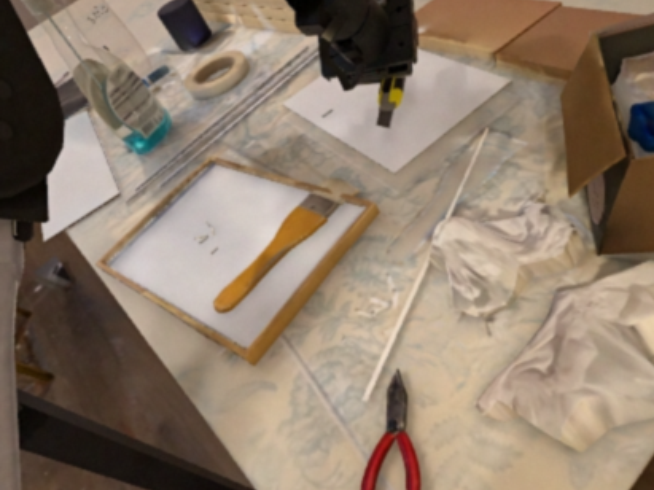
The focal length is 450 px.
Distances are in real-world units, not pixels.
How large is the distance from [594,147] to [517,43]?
33.9cm

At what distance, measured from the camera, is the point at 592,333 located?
0.283 metres

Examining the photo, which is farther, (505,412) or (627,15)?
(627,15)

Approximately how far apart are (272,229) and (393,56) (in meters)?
0.224

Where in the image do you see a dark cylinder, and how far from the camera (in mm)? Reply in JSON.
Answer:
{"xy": [182, 21], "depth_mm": 1055}

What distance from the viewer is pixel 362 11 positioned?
1.392 feet

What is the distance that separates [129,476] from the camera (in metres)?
0.741

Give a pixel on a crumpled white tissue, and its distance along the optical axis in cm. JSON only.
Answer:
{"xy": [494, 247], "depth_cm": 37.7}

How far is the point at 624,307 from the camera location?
11.43 inches

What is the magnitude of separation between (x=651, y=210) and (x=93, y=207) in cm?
74.5

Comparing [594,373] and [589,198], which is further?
[589,198]

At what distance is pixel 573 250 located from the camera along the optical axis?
0.358 metres

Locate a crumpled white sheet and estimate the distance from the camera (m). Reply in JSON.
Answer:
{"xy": [586, 349], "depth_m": 0.276}

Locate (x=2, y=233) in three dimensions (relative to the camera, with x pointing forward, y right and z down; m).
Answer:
(0.200, -0.114, 0.000)

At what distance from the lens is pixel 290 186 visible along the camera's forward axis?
59.8cm

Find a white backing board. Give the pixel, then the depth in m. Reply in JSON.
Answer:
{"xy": [252, 213], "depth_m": 0.592}

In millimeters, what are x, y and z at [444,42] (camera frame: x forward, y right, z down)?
(673, 179, -277)

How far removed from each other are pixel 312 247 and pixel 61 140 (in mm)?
315

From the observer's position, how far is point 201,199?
2.170ft

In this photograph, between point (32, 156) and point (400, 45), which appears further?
point (400, 45)

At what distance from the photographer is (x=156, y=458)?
30.09 inches
